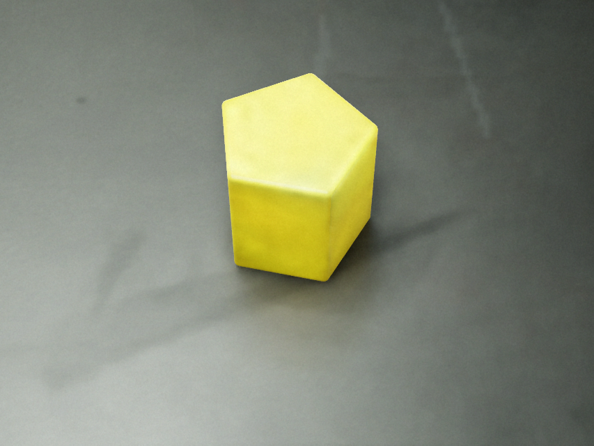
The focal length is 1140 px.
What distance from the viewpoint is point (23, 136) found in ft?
1.11

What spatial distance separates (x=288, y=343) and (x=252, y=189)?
4.4 cm

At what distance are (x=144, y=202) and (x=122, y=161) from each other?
1.7 centimetres

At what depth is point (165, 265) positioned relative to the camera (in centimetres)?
31.2

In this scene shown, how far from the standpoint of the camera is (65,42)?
361 mm

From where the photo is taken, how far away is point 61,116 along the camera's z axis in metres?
0.34

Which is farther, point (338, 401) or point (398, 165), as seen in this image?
point (398, 165)

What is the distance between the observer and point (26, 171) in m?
0.33

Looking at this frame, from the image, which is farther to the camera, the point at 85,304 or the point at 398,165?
the point at 398,165

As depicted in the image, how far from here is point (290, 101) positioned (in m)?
0.29

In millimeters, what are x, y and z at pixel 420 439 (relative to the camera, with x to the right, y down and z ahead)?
(30, 53, 282)

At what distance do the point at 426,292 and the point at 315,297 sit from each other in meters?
0.03

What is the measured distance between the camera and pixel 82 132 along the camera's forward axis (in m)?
0.34

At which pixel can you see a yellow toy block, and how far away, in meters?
(286,227), 0.291 meters

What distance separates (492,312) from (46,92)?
15.1 centimetres

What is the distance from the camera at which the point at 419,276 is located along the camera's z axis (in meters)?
0.31

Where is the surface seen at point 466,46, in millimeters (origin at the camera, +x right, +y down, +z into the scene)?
(54, -56, 360)
